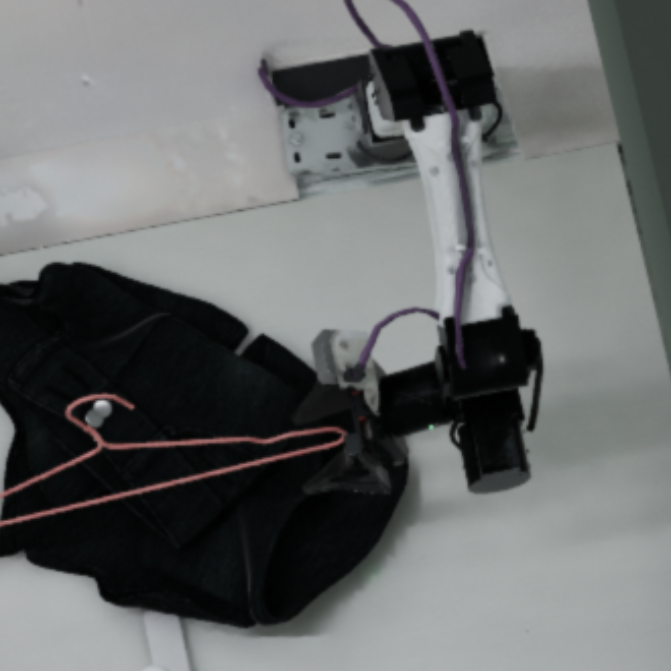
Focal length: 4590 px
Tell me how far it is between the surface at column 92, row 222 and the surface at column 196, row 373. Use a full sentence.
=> The vector from the surface at column 92, row 222 to the surface at column 196, row 373 has a length of 0.2 m.
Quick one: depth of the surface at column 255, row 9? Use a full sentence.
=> The scene depth at the surface at column 255, row 9 is 4.4 m.
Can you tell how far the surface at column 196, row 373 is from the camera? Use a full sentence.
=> The surface at column 196, row 373 lies at roughly 4.2 m from the camera.
